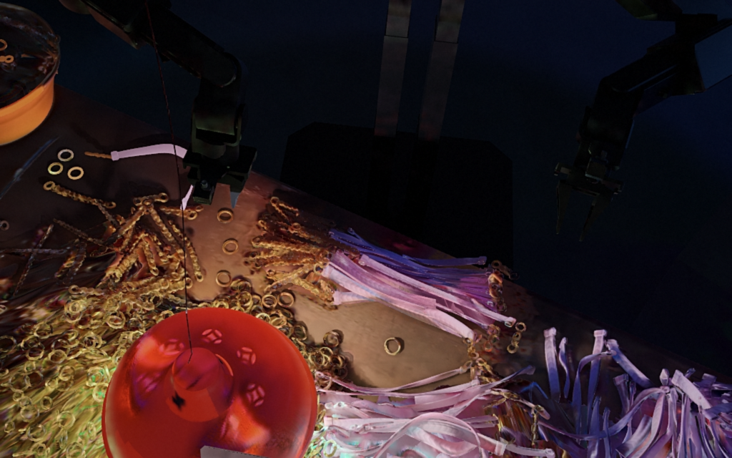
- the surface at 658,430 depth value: 1.25 m.
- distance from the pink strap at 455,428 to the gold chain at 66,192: 0.82 m.
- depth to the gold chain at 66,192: 1.53 m.
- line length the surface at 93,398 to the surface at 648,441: 0.83 m.
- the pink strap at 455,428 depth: 1.23 m.
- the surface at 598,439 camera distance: 1.26 m.
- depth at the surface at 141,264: 1.43 m.
